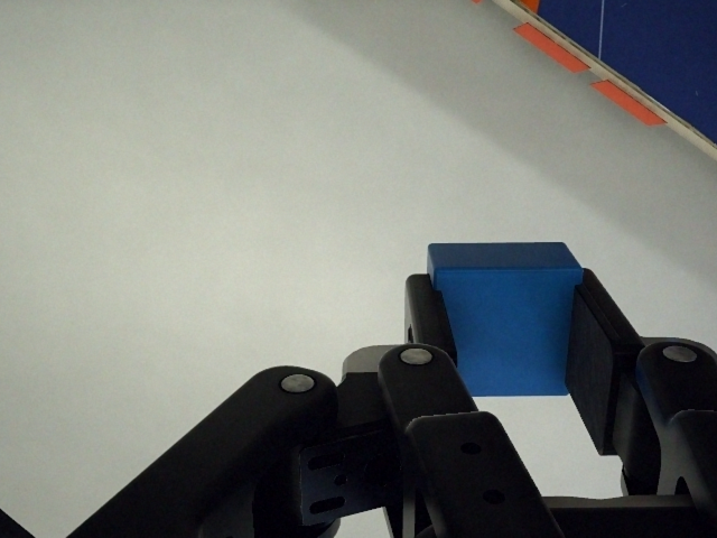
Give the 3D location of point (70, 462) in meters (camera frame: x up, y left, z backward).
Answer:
(-0.083, 0.124, -0.344)

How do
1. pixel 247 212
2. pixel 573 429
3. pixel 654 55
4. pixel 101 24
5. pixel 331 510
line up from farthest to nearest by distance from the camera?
1. pixel 573 429
2. pixel 247 212
3. pixel 101 24
4. pixel 654 55
5. pixel 331 510

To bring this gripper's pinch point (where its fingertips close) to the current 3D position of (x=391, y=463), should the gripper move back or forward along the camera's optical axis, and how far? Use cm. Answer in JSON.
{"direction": "back", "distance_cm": 4.8}

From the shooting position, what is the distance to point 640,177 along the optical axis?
29.3 centimetres

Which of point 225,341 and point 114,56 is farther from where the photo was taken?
point 225,341

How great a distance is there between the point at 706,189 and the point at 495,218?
0.08 meters

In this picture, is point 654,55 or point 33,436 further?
point 33,436

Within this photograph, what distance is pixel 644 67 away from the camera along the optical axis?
0.723 ft

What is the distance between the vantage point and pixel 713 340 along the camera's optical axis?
323 millimetres

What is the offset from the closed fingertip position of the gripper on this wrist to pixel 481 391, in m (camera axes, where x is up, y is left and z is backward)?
(-0.016, 0.004, 0.006)

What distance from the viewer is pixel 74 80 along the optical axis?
275 millimetres

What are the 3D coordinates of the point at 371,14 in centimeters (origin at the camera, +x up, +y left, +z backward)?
(8.5, -0.4, -26.7)

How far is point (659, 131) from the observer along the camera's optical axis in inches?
11.26

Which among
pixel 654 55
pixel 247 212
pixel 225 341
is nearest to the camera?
pixel 654 55

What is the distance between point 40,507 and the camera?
0.35 meters

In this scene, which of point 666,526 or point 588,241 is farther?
point 588,241

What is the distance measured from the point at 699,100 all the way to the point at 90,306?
227 millimetres

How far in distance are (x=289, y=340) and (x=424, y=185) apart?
0.08 metres

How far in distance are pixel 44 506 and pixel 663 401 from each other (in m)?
0.31

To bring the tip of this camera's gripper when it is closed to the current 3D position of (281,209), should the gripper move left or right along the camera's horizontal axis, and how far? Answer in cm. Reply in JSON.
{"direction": "left", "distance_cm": 5.8}

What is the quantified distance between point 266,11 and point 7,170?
4.36 inches

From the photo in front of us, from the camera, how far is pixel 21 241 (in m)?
0.30

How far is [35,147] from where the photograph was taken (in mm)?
284

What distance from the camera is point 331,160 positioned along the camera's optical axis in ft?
0.95

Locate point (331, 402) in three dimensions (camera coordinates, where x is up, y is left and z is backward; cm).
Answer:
(-2.0, 0.4, -11.7)

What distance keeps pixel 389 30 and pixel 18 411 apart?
0.22 m

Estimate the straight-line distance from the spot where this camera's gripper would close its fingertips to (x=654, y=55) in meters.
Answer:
0.10
